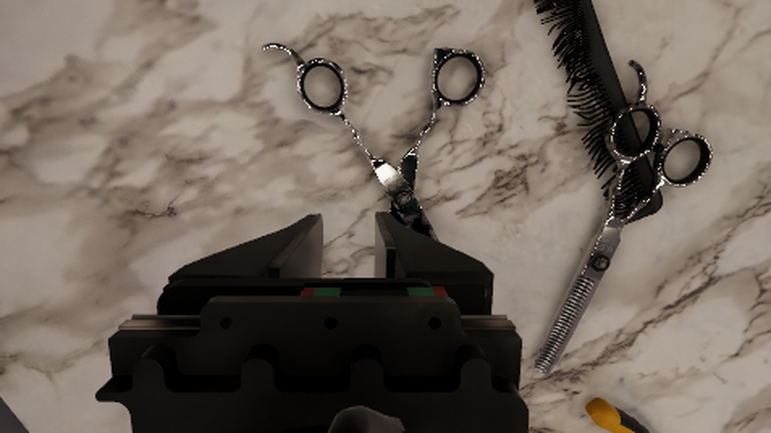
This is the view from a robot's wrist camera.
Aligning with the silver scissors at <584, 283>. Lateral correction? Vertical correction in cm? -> 12.5 to the right, then 3.2 down
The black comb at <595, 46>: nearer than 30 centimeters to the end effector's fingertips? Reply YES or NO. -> YES
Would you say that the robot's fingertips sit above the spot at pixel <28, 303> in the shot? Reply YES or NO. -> YES
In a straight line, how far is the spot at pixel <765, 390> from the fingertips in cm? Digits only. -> 27.0
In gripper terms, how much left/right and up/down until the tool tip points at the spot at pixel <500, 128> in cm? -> 7.6 to the right, then 4.9 up
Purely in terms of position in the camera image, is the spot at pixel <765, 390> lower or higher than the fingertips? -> lower
